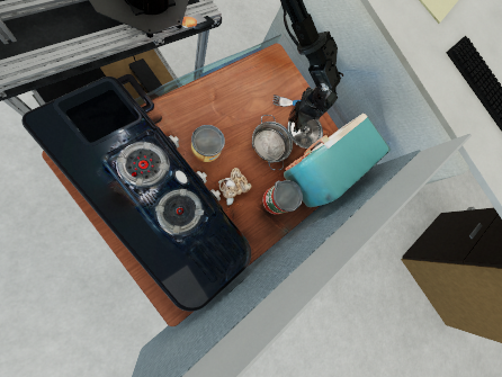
When the tomato sauce can located at [283, 196] and the silver pan located at [277, 136] are compared by distance to the camera, the closer is the tomato sauce can.
Of the dark blue toy stove located at [95, 161] and the keyboard, the more distant from the viewpoint is the keyboard.
The estimated width of the teal toy microwave is 4.6 inches.
In the real scene, the tomato sauce can located at [283, 196] and the teal toy microwave located at [317, 171] are separated by 3.8 inches, point to point.
The depth of the teal toy microwave is 22.1 inches.
